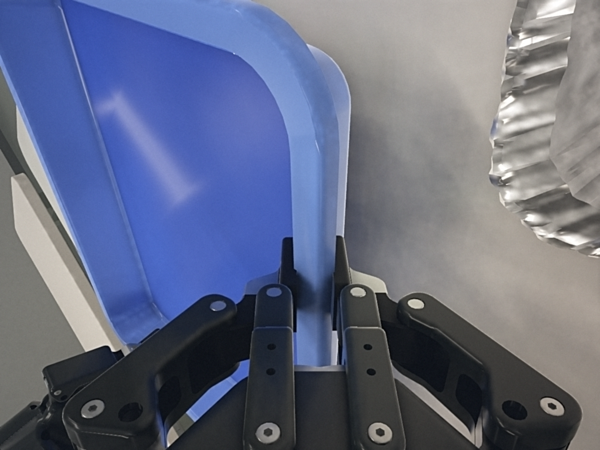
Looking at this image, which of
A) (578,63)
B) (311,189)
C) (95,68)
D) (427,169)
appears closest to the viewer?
(578,63)

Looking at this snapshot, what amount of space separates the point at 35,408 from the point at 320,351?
0.371m

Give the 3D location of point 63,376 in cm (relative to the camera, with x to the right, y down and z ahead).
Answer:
(-20.5, 13.2, 40.3)

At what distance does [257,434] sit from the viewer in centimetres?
10.5

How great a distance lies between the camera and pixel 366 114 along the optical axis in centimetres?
20.3

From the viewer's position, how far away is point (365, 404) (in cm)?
11.2

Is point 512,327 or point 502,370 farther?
point 512,327

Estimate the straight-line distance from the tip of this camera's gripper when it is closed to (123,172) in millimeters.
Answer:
229

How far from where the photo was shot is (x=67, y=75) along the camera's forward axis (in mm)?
332

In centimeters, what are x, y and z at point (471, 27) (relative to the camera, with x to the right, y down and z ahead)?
(5.7, -6.5, 15.4)

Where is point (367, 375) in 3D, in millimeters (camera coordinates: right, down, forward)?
(17, 39, 120)

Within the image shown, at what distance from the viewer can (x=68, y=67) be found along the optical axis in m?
0.329

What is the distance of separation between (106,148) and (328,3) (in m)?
0.246

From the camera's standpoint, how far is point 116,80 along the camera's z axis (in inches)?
11.87

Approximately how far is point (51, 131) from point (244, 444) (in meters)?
0.320

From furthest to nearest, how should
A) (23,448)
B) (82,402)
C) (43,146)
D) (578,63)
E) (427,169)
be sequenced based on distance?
(23,448), (43,146), (427,169), (82,402), (578,63)

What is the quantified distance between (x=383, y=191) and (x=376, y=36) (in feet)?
0.223

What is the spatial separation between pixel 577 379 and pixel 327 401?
12.0 centimetres

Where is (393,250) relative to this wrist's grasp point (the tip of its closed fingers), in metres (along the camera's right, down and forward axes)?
(0.040, -0.001, 0.026)

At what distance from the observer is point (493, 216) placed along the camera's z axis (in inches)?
7.03

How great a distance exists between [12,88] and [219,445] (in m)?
0.314

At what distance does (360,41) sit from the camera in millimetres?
189

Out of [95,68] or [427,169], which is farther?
[95,68]

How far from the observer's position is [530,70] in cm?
10.1

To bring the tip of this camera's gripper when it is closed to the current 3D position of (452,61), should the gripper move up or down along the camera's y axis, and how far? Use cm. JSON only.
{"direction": "up", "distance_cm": 7.0}

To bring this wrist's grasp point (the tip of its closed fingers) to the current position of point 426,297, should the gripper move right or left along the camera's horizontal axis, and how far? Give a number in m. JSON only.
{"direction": "right", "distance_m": 0.036}

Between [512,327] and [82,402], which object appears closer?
[82,402]
